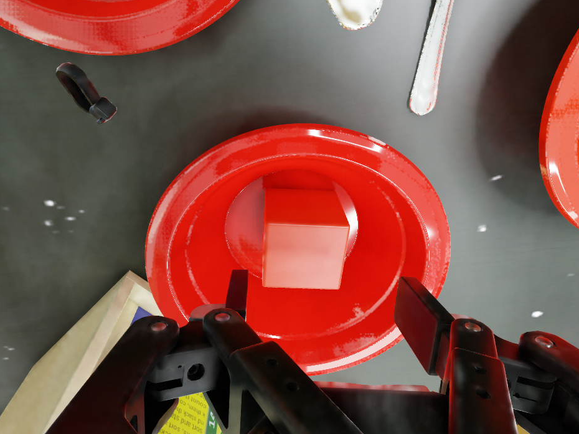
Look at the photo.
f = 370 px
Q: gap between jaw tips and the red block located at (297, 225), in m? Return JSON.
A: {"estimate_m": 0.043}
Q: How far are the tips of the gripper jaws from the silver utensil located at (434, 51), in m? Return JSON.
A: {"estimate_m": 0.145}
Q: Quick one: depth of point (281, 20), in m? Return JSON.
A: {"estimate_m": 0.202}
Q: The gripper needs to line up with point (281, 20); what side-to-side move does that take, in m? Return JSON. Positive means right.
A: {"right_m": -0.014}
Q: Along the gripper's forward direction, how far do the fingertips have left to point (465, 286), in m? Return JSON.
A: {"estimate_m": 0.105}
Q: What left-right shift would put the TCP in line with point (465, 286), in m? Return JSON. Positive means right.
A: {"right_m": 0.131}
